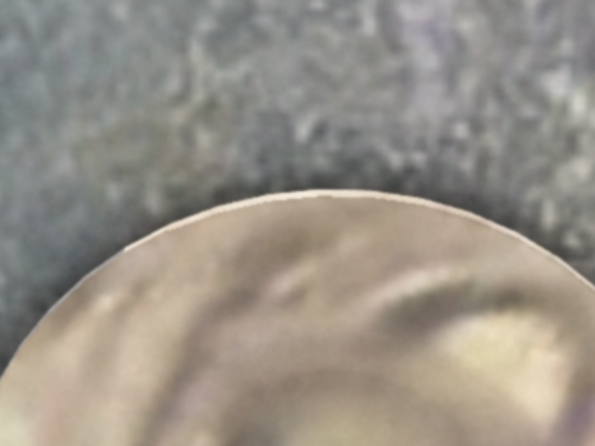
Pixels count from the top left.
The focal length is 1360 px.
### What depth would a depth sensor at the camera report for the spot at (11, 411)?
7.0 in

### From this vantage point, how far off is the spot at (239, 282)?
6.8 in

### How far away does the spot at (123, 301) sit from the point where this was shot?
6.8 in

